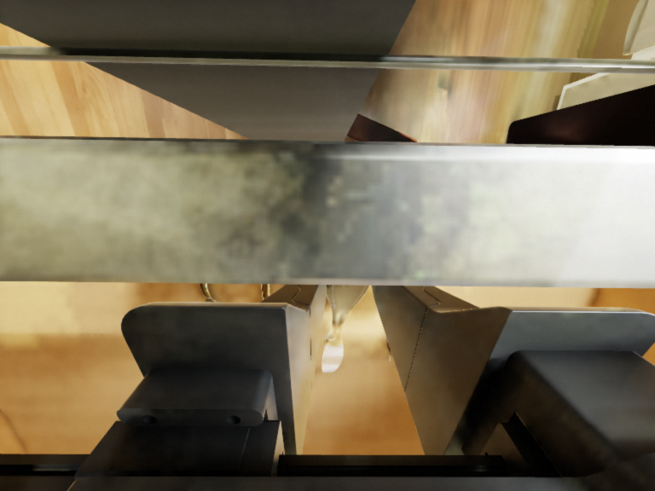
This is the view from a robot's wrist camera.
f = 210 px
- Point (617, 53) — depth?
- Approximately 0.676 m.
- Which of point (117, 324) and point (129, 79) is the camera farther from?
- Point (117, 324).
- How far into the scene is point (421, 376), counting from the camera?
- Approximately 0.063 m.
- Point (408, 447) — depth?
- Approximately 0.331 m.
- Taking depth into account, what's the distance between point (421, 376) and point (546, 189)?
- Approximately 0.060 m.
- distance from camera to point (424, 424)?
- Approximately 0.063 m.
